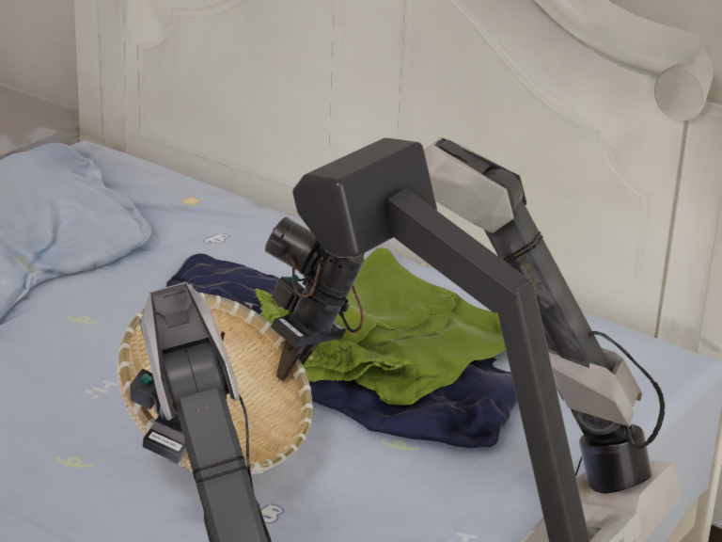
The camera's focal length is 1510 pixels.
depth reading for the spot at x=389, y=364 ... 2.21 m
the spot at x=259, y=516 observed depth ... 1.48 m
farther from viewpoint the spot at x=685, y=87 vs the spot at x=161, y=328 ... the spot at x=685, y=87
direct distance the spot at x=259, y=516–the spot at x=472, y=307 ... 1.11 m
